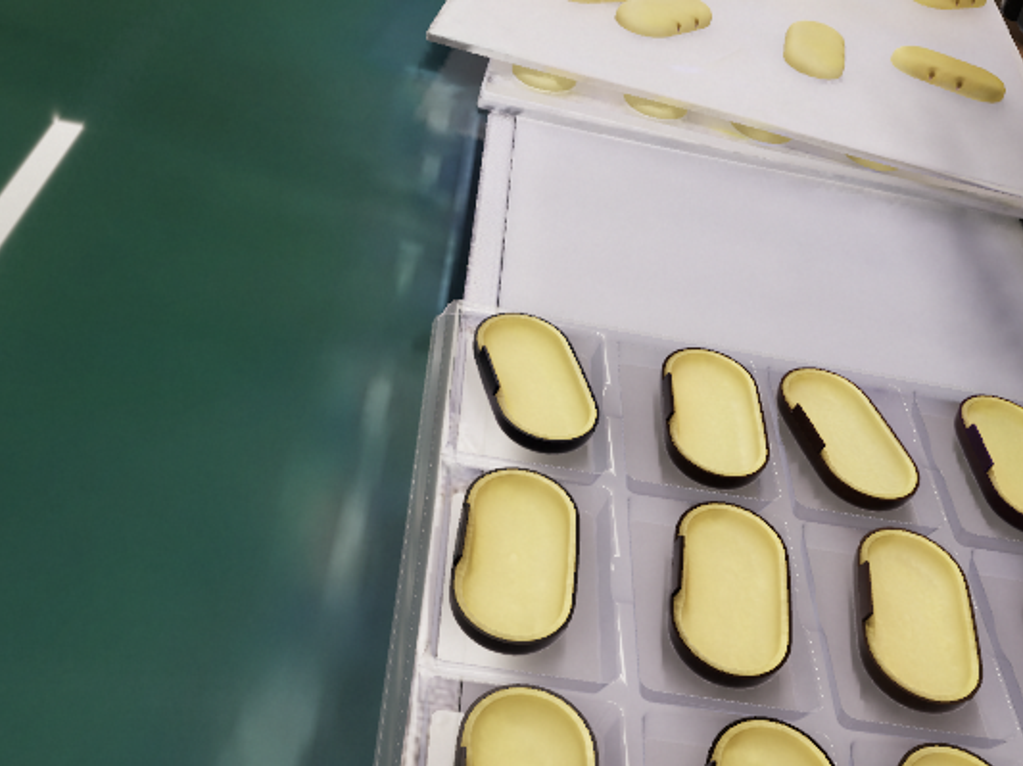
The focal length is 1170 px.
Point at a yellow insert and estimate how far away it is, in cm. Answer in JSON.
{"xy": [956, 70], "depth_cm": 81.0}
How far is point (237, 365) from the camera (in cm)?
50.0
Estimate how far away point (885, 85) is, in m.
0.80
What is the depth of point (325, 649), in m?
0.40
